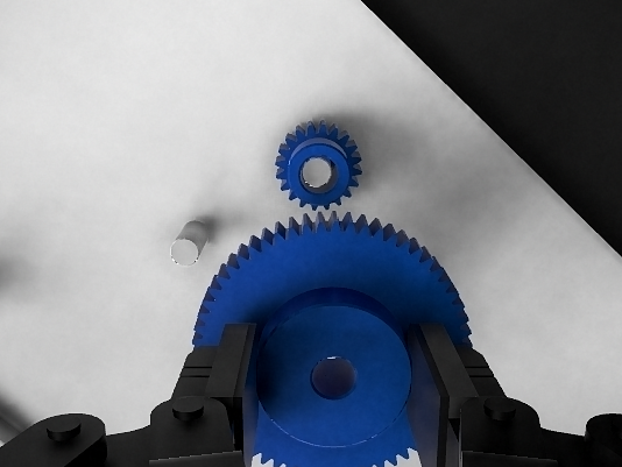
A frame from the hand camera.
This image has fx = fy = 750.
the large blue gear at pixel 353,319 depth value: 15.4 centimetres
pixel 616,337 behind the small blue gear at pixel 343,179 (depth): 3.3 centimetres
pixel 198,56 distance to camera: 19.9 centimetres
